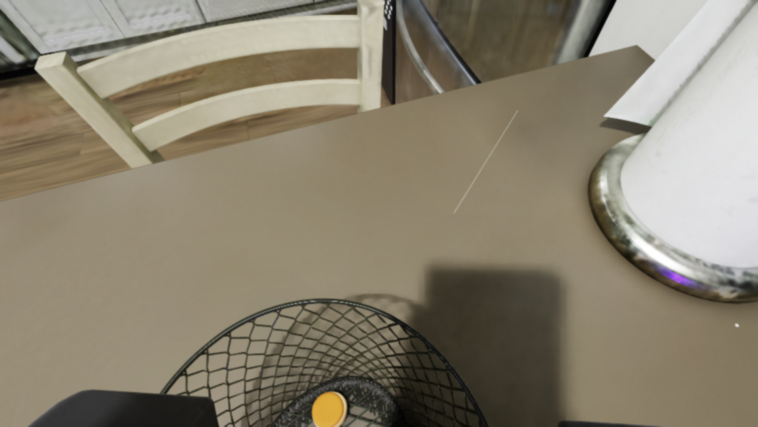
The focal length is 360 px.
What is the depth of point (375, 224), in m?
0.35
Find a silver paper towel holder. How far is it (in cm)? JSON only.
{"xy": [679, 266], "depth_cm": 29.3}
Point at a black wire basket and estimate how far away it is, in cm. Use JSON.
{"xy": [369, 392], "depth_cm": 26.8}
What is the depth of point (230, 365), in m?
0.29
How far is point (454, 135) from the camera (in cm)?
41.2
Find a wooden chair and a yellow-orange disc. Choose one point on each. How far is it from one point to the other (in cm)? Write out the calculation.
Wooden chair: at (172, 54), depth ≈ 50.9 cm
Yellow-orange disc: at (326, 411), depth ≈ 25.6 cm
Gap across the image ≈ 44.3 cm
Depth gap = 50.9 − 25.6 = 25.3 cm
Straight-line distance = √(gap across the image² + depth gap²) = √(44.3² + 25.3²) = 51.0 cm
